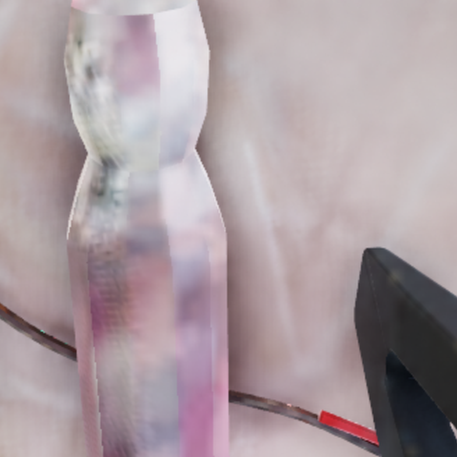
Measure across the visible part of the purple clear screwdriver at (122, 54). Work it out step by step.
Actual span: about 1.8 cm
Endpoints: (64, 55), (208, 53)
Apparent span = sqrt((208 - 64)^2 + (55 - 53)^2) = 144 px
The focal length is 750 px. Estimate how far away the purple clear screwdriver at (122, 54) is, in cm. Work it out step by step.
Depth = focal length * actual span / apparent span = 750 * 1.8 / 144 = 9.4 cm
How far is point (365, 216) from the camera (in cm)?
12.6
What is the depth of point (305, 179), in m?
0.124
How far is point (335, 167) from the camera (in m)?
0.123
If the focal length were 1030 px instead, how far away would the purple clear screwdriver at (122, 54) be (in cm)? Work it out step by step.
Depth = focal length * actual span / apparent span = 1030 * 1.8 / 144 = 12.9 cm
